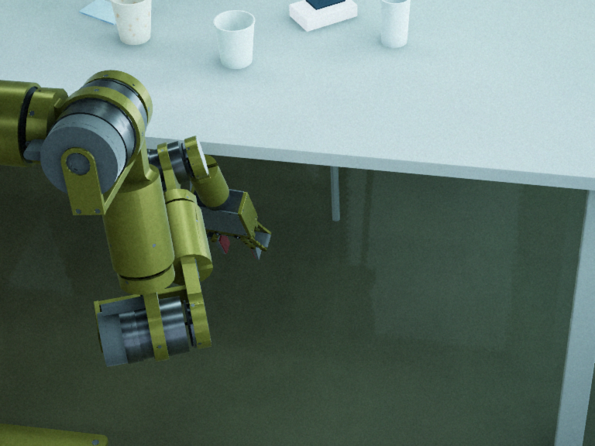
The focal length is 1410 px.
A straight line from the white rectangular block seen at (338, 12) to the point at (88, 187) would be 3 ft long.
The real-world distance between the point at (159, 242) and the point at (336, 78) is approximately 2 ft.
The Euclidean distance from the point at (8, 441) to the point at (196, 101) measures 2 ft.
A string stretched from the point at (432, 0) to the point at (189, 266) would measure 3 ft.
From where the picture was taken, the tall white cup seen at (390, 14) is about 8 ft away.
The white rectangular block seen at (338, 12) is at a depth of 8 ft.
The camera is separated from the point at (432, 0) by 9 ft.
Seen from the camera, the point at (159, 242) lies at a depth of 6 ft.
